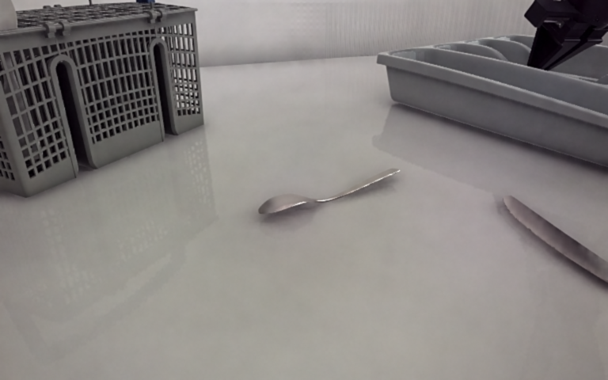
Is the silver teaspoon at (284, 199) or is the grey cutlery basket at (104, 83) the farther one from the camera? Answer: The grey cutlery basket is more distant.
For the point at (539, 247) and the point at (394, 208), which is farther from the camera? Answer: The point at (394, 208) is the more distant one.
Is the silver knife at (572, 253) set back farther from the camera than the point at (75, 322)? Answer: Yes.
